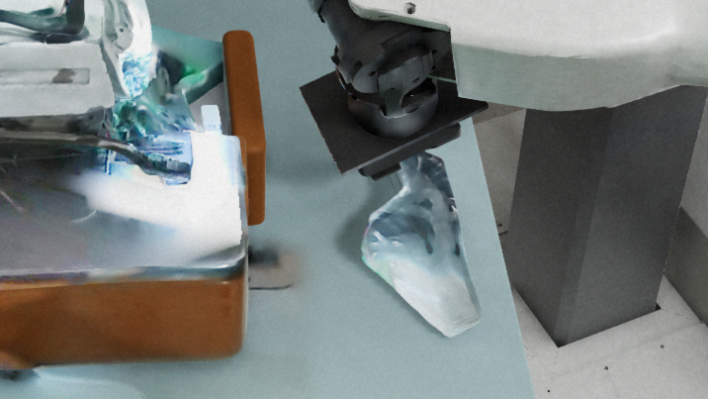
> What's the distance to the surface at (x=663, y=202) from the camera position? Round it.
about 173cm
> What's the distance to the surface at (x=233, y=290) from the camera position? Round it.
about 112cm
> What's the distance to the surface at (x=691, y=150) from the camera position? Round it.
about 169cm
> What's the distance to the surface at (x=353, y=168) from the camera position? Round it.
about 115cm
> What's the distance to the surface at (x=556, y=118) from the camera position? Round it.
about 168cm
